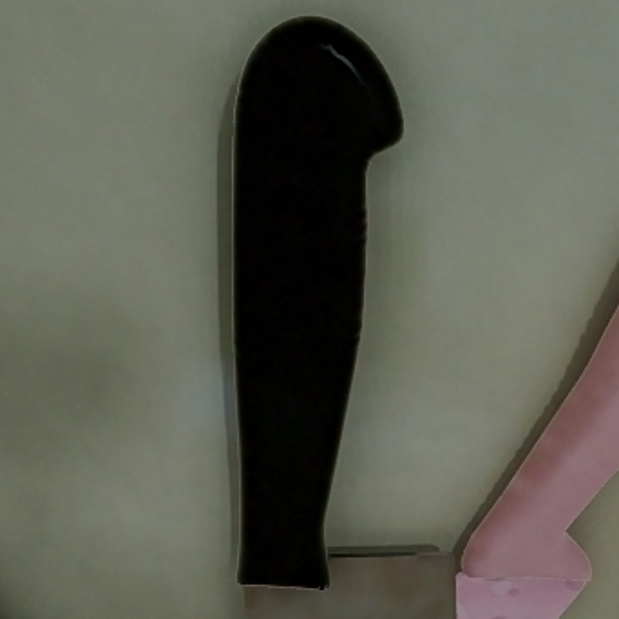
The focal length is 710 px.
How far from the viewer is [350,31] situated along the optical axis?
14.0 cm

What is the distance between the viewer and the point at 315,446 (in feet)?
0.533

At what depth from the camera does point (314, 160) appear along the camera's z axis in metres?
0.143

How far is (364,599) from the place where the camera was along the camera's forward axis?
18.6cm

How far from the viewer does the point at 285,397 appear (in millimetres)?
159

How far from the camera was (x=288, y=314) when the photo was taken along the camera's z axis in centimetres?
15.2

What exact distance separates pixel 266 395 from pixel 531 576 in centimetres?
8.7

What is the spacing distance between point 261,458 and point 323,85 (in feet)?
0.265

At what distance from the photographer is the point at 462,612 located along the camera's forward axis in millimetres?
189

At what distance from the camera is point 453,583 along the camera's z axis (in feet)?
0.605

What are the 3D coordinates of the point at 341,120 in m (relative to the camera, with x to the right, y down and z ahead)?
(0.006, -0.035, 0.141)

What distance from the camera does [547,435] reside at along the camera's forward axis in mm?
174

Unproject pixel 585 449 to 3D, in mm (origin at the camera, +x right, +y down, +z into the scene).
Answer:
(65, 33, 164)

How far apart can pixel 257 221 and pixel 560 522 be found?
0.344 ft

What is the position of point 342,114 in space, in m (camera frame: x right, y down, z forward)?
(0.006, -0.036, 0.140)
